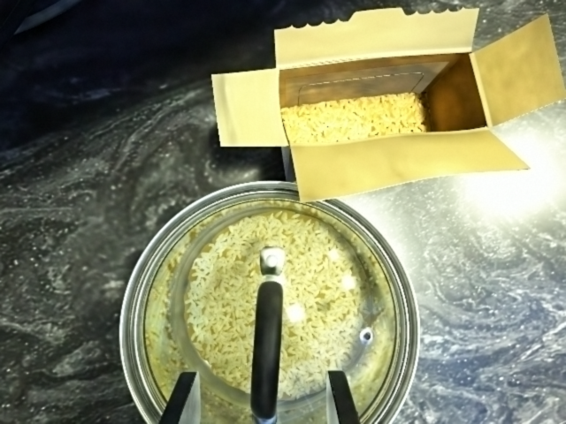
Say the depth of the open food box near (378, 51). Measure in cm. Digits only. 20.1
Would pixel (163, 164) be farther from the viewpoint than the silver pot near (217, 194)? (Y/N) Y
Along the viewing direction, how far away is pixel (25, 415)? Measure in cm. Digits only. 30.7
From where this photo was taken, how far away is pixel (7, 117)? Measure in cm. Digits only. 32.5
If you measured from the camera, would pixel (319, 202) or pixel (217, 0) be closer? pixel (319, 202)
